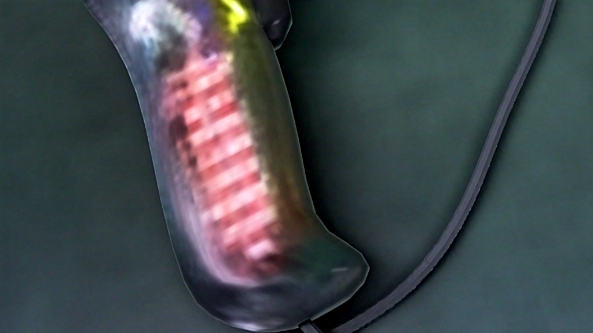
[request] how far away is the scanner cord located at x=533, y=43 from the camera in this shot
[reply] It's about 25.2 cm away.
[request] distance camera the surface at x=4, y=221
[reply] 27.1 cm or so.
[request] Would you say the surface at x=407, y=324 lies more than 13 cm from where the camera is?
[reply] Yes.
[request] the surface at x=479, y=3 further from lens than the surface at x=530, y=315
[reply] Yes.
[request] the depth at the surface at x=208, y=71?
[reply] About 23.2 cm from the camera.
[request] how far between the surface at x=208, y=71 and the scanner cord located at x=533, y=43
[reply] 12.1 cm or so.
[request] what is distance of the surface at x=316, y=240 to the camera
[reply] Around 21.2 cm.
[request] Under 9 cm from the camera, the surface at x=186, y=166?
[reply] No.
